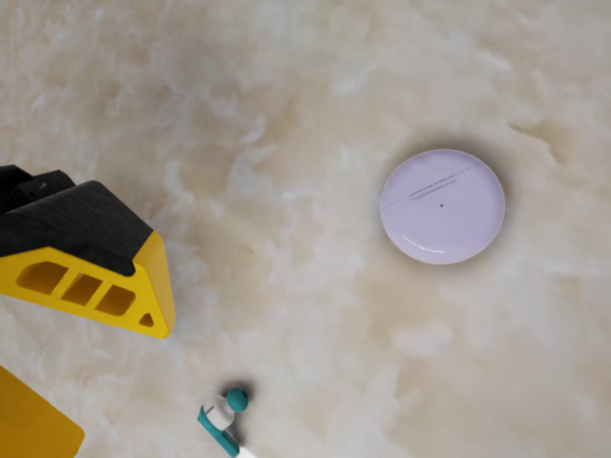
The purple charging case at (469, 198) sits 140 millimetres from the camera.
Point (578, 188) sits 147 millimetres from the camera.
The difference in camera distance, point (157, 344) minus point (581, 334), is 68 millimetres.
